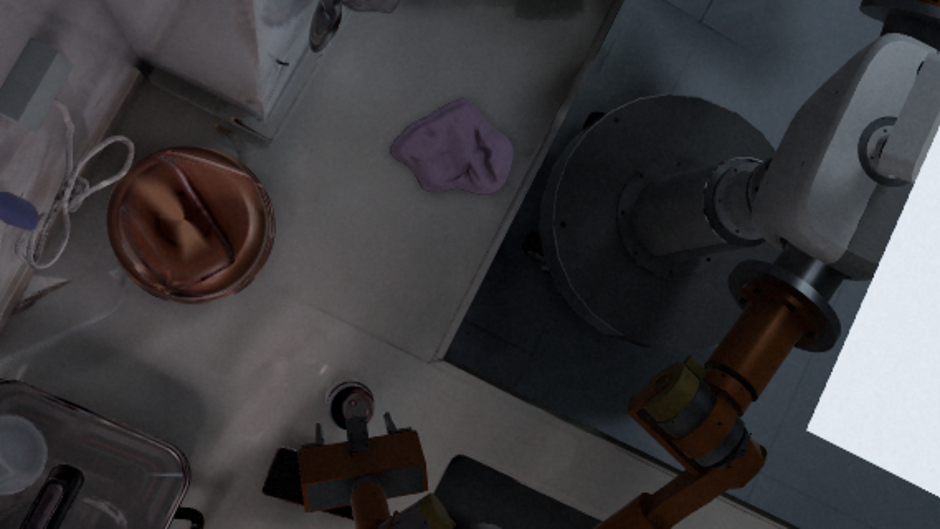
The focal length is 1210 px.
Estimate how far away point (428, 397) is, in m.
1.948
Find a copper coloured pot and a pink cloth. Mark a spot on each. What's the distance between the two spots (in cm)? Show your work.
Copper coloured pot: at (194, 209), depth ≈ 168.0 cm
Pink cloth: at (445, 139), depth ≈ 196.7 cm
Difference in the image plane ≈ 32.9 cm
Depth difference = 196.7 − 168.0 = 28.7 cm
Straight-line distance = √(difference in the image plane² + depth difference²) = √(32.9² + 28.7²) = 43.7 cm
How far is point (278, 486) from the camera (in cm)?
184.2
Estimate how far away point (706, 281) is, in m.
2.556
